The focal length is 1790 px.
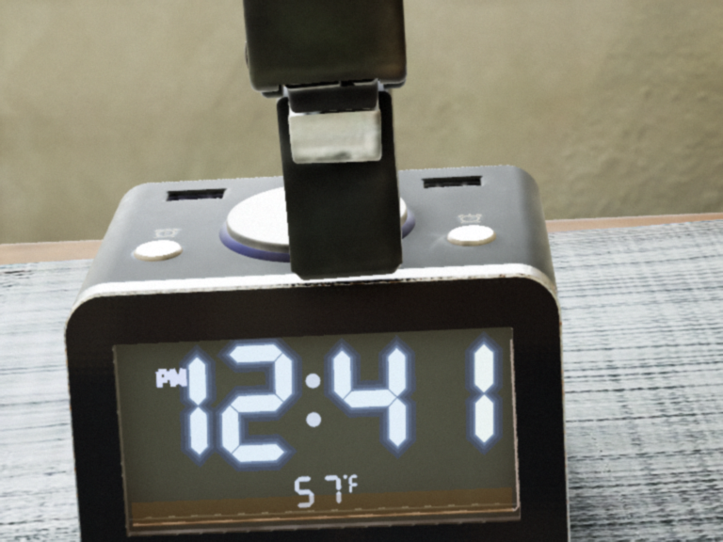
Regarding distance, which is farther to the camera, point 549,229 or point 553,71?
point 553,71

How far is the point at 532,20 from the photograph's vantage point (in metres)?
0.630

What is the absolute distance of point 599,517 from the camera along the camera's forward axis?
1.288 ft

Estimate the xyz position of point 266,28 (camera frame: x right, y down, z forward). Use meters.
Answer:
(-0.016, -0.040, 0.298)

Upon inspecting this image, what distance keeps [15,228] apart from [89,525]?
32.5 cm

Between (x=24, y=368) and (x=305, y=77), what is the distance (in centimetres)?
20.7

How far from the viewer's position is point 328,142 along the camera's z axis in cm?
32.0

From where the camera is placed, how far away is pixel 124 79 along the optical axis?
0.646 meters

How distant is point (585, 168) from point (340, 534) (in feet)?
1.037

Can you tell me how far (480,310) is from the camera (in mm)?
351

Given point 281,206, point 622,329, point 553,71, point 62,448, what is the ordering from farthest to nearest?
point 553,71, point 622,329, point 62,448, point 281,206

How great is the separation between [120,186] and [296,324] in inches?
12.62

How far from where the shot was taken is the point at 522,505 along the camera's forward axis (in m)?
0.356

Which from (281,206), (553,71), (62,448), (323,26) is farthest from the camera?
(553,71)

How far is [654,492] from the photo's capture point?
40.1cm

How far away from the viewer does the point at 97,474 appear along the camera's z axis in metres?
0.359

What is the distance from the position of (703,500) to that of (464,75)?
273 millimetres

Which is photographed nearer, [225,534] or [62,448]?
[225,534]

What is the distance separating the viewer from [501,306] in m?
0.350

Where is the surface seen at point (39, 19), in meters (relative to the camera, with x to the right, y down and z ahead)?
(-0.115, -0.090, 0.639)

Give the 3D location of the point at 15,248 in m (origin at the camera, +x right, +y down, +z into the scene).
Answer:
(-0.111, -0.007, 0.575)

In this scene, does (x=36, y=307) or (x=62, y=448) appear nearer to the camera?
(x=62, y=448)

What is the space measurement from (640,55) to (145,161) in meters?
0.183
